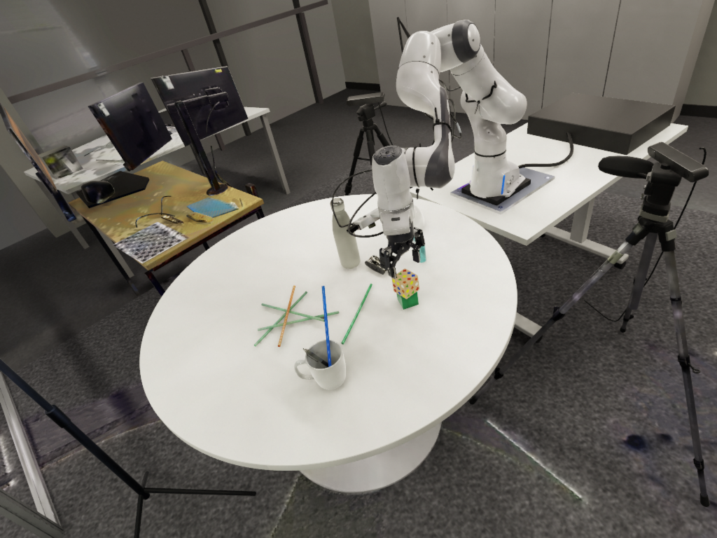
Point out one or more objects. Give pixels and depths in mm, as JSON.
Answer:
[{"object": "patterned cube", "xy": [409, 279], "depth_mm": 1144}, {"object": "white cup", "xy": [325, 375], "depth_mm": 972}]

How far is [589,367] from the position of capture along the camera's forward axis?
1774 millimetres

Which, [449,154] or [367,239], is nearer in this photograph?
[449,154]

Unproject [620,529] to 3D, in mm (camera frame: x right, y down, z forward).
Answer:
(835, 831, 1308)

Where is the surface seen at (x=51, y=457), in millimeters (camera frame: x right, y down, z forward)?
(-1418, 871, 1891)

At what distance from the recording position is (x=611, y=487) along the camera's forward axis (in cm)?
140.4

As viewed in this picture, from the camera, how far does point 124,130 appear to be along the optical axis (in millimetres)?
1945

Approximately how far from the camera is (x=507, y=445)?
157.6cm

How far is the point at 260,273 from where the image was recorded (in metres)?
1.470

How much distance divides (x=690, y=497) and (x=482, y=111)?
144.3cm

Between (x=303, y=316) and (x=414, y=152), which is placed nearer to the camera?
(x=414, y=152)

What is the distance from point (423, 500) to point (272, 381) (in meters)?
0.810

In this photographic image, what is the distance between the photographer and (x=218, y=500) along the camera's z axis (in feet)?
5.258

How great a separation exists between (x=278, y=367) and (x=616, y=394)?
4.579ft

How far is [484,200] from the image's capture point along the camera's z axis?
1.568m

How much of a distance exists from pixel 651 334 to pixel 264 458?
1800mm

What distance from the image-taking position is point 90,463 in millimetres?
1832

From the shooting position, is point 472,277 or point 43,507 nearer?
point 472,277
